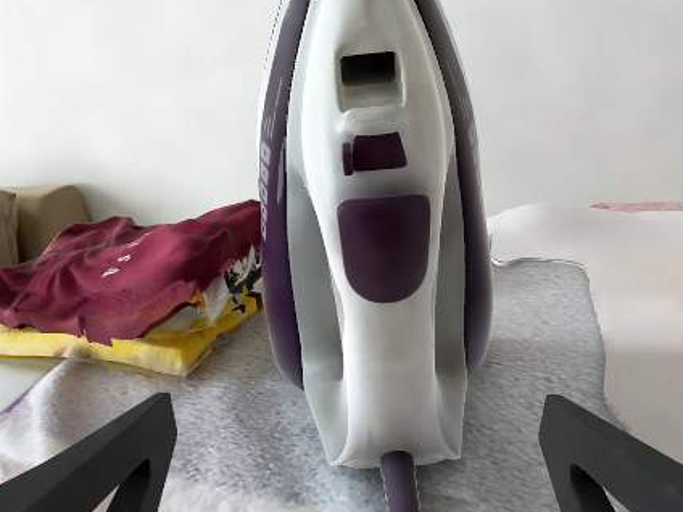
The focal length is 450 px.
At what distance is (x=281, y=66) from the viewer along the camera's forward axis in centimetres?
18.7

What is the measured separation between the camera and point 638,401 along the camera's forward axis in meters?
0.233

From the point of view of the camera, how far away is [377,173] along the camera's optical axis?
0.450ft

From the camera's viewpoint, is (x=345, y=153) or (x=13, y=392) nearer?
(x=345, y=153)

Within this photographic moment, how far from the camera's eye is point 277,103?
0.192 meters

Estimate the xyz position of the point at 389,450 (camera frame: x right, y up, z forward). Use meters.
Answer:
(0.020, -0.080, 0.192)

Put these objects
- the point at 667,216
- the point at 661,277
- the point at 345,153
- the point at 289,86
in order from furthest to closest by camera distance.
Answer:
the point at 667,216 → the point at 661,277 → the point at 289,86 → the point at 345,153

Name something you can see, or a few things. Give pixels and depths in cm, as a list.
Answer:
- folded maroon shirt [128, 289]: 27.8 cm

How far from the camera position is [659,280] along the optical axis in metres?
0.336

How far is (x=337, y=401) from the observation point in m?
0.201

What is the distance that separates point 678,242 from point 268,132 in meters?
0.403

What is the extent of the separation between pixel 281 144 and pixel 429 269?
0.089 m

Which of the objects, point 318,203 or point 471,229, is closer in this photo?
point 318,203

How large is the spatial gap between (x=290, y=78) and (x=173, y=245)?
0.493 ft

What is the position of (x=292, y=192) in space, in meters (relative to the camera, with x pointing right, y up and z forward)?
(-0.022, 0.029, 0.199)

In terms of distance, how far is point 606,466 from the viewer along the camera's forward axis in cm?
8.4

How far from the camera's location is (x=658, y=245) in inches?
15.96

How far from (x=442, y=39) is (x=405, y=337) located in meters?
0.121
